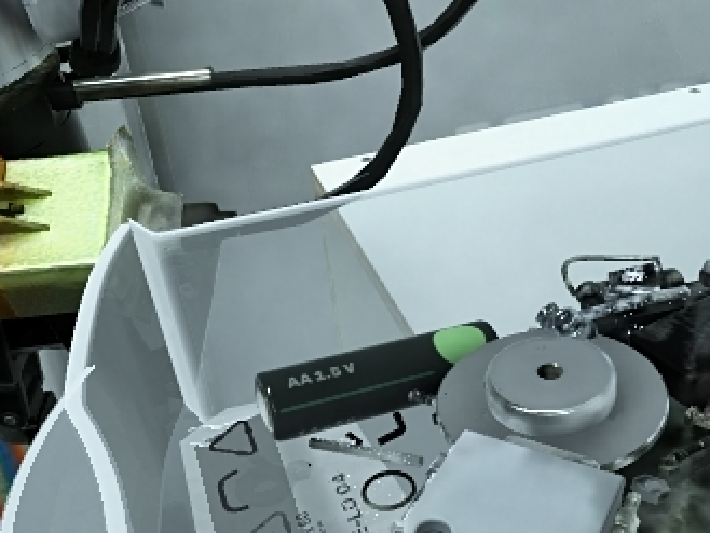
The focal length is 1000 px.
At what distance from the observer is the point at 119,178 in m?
0.259

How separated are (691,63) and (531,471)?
135.0cm

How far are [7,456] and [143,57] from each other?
0.482m

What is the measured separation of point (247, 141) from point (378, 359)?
111.7cm

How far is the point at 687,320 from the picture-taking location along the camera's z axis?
0.200 meters

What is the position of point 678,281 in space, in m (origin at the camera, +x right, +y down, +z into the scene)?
(0.071, 0.003, 0.212)

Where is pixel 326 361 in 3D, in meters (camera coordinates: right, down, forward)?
(-0.005, 0.019, 0.197)

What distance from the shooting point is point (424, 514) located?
15.1 cm

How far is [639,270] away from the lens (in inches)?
8.21

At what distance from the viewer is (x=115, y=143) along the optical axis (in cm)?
26.6

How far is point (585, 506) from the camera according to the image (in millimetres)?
150

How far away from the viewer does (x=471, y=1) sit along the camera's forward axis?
30.4 cm

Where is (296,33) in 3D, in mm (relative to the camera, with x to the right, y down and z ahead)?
(-66, -280, 1241)

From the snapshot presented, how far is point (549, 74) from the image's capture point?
134.5 cm

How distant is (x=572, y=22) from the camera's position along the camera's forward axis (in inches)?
51.85
